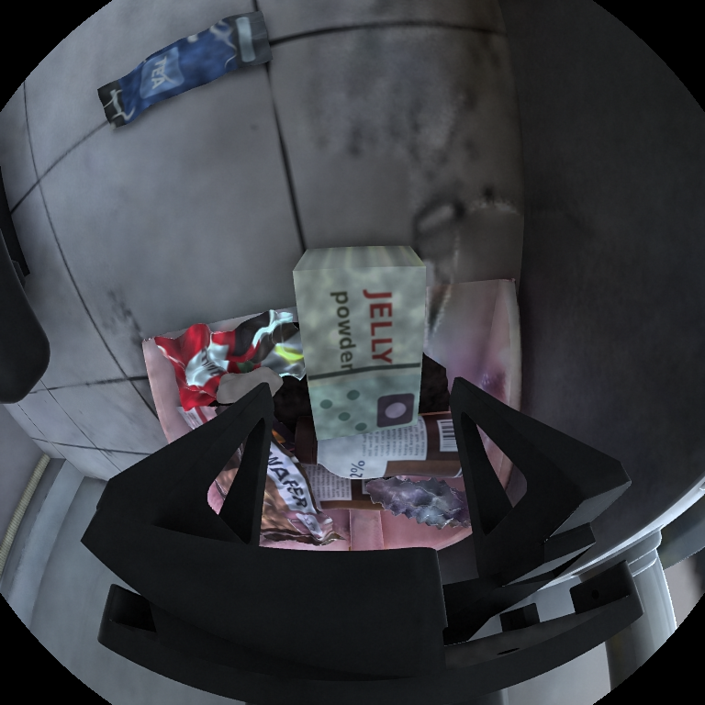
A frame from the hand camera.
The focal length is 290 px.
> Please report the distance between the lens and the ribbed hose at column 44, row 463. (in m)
The camera is 0.350m from the ribbed hose at column 44, row 463.
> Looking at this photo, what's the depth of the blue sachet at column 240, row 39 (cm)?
I'd estimate 7.8cm.
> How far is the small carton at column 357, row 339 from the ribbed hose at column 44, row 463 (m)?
The distance is about 0.744m.
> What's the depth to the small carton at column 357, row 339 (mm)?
I'd estimate 144mm.
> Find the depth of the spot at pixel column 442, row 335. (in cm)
Around 19.3cm.
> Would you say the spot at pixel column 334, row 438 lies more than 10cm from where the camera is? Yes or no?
Yes
